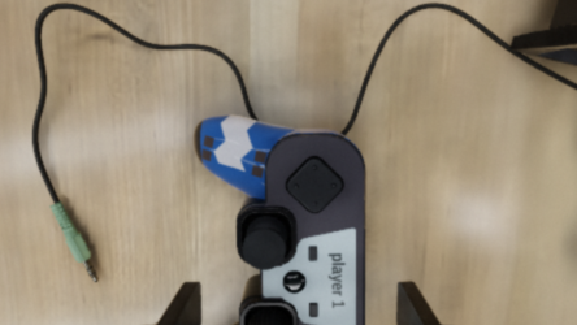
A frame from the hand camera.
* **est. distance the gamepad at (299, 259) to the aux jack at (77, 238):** 130 millimetres
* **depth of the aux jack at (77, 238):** 209 millimetres
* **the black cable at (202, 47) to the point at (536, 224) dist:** 217 millimetres
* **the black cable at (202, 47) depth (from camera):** 189 millimetres
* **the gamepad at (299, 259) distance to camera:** 171 millimetres
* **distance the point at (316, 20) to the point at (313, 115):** 52 millimetres
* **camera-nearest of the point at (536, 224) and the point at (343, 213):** the point at (343, 213)
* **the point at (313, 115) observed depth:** 198 millimetres
